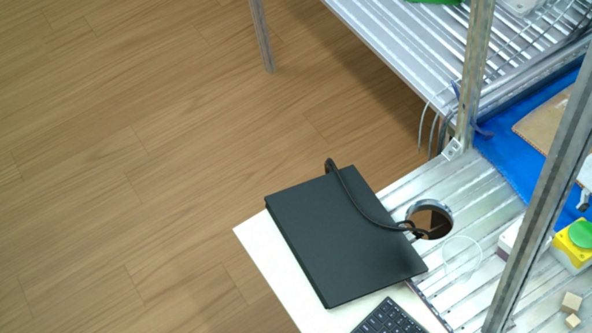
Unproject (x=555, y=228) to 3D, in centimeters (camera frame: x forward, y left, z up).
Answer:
(130.8, -52.8, -12.5)

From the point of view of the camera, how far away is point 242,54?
278.6 cm

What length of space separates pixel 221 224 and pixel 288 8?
113.5 cm

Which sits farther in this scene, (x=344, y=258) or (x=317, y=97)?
(x=317, y=97)

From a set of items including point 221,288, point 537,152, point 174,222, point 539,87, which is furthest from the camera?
point 174,222

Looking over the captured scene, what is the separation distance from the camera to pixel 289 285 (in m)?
1.308

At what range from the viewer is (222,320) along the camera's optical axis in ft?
6.853

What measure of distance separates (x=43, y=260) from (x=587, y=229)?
6.028ft

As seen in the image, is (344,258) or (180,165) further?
(180,165)

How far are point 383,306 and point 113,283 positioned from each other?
4.171 ft

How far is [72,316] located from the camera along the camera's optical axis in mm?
2164

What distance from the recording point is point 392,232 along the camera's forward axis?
4.355 ft

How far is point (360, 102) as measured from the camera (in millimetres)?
2547

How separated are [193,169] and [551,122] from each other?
1.404 m

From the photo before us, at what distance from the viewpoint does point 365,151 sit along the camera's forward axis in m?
2.406

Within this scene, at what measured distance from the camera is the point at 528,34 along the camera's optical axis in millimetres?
1559

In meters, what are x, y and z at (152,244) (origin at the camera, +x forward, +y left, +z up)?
(2.288, 0.511, -0.279)

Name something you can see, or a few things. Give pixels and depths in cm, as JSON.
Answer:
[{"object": "clear plastic cup", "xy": [461, 261], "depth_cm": 128.4}, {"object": "wooden cube", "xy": [569, 301], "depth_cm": 118.9}, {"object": "laptop", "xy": [359, 257], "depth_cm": 130.4}]
